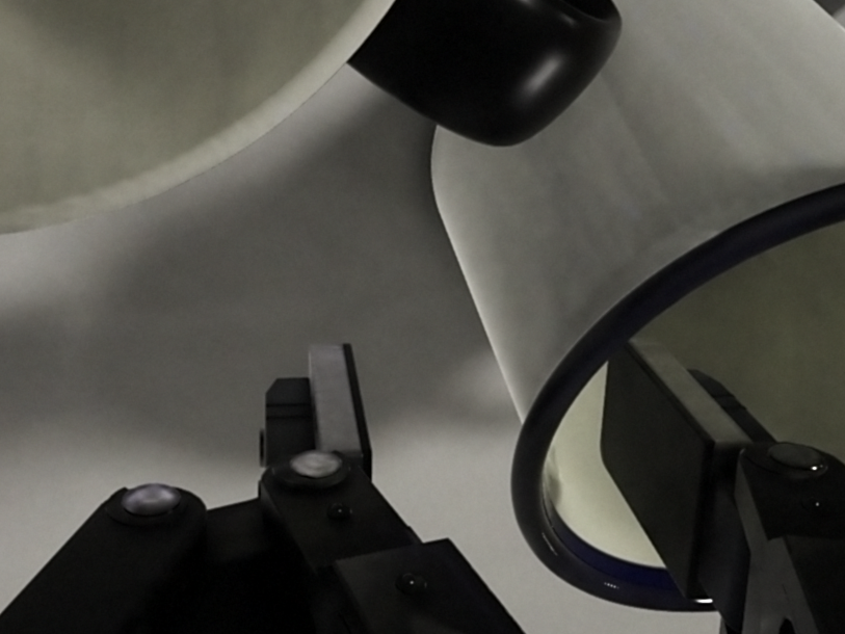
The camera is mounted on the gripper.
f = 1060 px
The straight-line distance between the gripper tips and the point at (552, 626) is eight inches.
